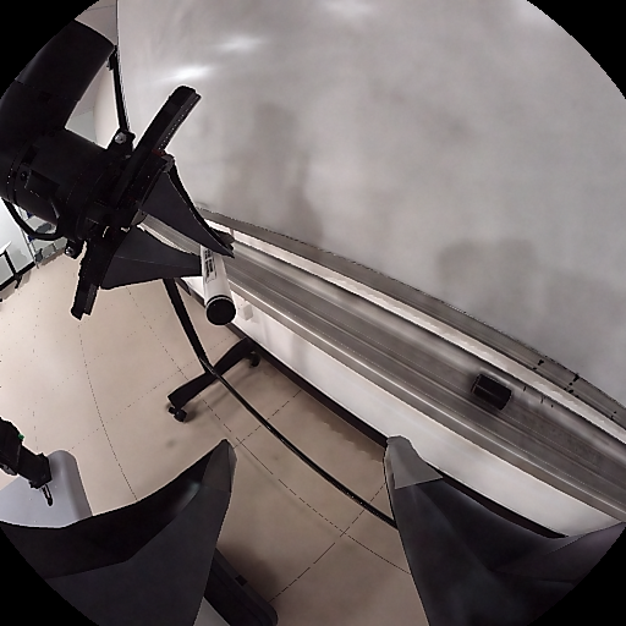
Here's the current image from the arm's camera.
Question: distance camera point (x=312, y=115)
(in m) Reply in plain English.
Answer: Point (x=312, y=115) sits 0.174 m from the camera.

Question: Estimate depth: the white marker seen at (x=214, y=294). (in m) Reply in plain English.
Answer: The distance between the lens and the white marker seen at (x=214, y=294) is 0.123 m.

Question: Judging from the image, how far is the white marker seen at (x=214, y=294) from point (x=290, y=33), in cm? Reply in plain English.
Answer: distance from the white marker seen at (x=214, y=294) to point (x=290, y=33) is roughly 22.6 cm

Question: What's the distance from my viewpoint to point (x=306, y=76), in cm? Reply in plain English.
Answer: The camera sees point (x=306, y=76) at a depth of 15.1 cm.

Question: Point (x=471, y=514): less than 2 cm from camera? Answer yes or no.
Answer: no

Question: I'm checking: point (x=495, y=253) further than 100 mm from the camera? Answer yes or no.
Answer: yes

